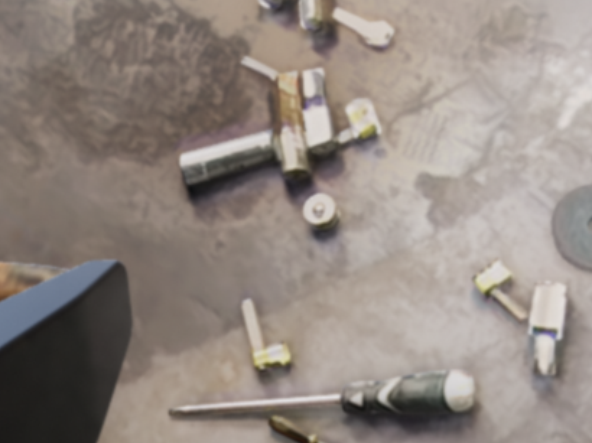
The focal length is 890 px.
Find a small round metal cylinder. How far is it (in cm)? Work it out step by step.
Position in the image: (327, 209)
Edge pixels: (313, 196), (330, 230)
Span in the image = sqrt((330 - 313)^2 + (230 - 196)^2) = 38 px
Real span ≈ 3.4 cm
Depth = focal length * real span / span in the image = 890 * 3.4 / 38 = 79.6 cm
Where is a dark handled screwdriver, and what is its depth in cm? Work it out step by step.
Position in the image: (431, 397)
Edge pixels: (169, 411), (474, 389)
Span in the image = sqrt((474 - 169)^2 + (411 - 389)^2) = 306 px
Real span ≈ 25.6 cm
Depth = focal length * real span / span in the image = 890 * 25.6 / 306 = 74.5 cm
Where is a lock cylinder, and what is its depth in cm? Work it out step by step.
Position in the image: (503, 274)
Edge pixels: (477, 290), (507, 265)
Span in the image = sqrt((507 - 477)^2 + (290 - 265)^2) = 39 px
Real span ≈ 3.2 cm
Depth = focal length * real span / span in the image = 890 * 3.2 / 39 = 73.0 cm
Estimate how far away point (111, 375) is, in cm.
10.5
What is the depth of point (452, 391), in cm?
69.2
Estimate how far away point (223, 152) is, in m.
0.82
